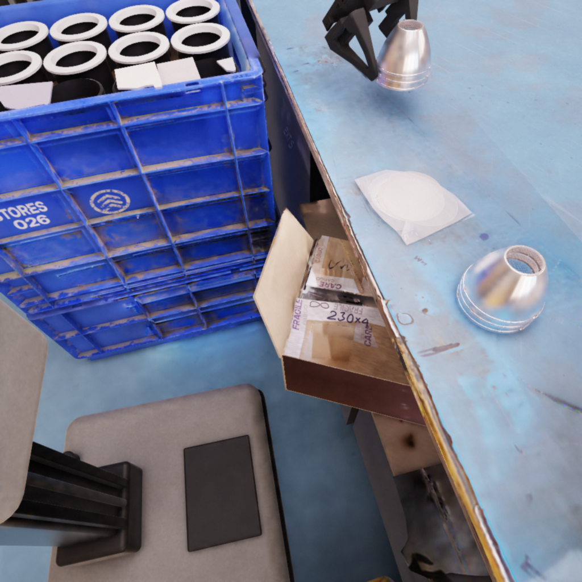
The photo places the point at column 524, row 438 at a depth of 11.8 inches.
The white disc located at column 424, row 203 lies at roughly 16.8 inches from the camera.
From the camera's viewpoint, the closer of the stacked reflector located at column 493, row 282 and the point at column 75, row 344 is the stacked reflector located at column 493, row 282.
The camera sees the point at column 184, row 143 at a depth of 28.3 inches.
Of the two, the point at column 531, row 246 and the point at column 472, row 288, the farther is the point at column 531, row 246.
